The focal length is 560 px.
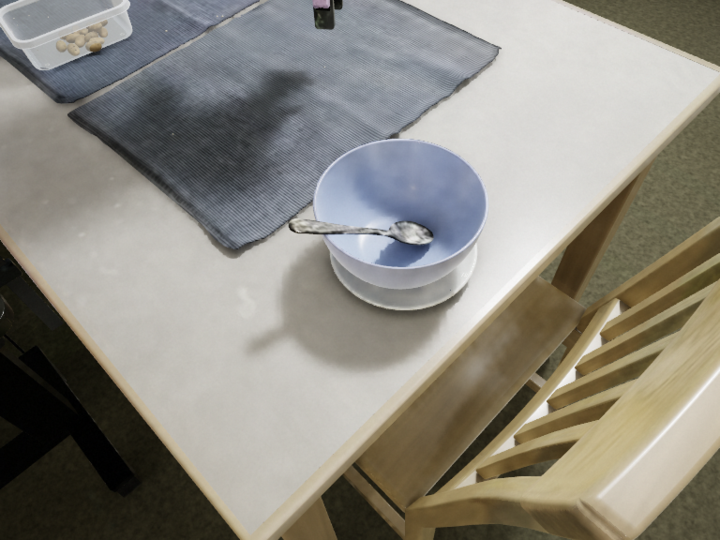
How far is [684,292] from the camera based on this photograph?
1.891 feet

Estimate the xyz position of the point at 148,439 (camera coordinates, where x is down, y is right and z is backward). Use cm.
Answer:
(36.8, -45.9, -122.1)

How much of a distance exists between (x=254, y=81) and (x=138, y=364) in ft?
1.286

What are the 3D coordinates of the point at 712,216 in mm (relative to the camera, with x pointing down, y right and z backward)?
(-145, 952, -1517)

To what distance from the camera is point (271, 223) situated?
57.3 cm

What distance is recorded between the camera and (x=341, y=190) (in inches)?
21.05

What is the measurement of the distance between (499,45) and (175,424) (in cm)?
60.4

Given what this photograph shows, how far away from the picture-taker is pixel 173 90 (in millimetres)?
705

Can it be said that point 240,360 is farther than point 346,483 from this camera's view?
No

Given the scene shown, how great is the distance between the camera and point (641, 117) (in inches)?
25.53

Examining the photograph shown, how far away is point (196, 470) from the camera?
1.434ft

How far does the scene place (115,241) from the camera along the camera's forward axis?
0.571 m

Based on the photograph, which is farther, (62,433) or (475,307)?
(62,433)

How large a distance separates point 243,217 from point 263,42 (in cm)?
30.6

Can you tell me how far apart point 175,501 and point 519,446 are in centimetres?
85.6

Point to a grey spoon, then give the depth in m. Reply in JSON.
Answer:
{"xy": [414, 231], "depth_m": 0.540}

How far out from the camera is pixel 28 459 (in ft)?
3.623
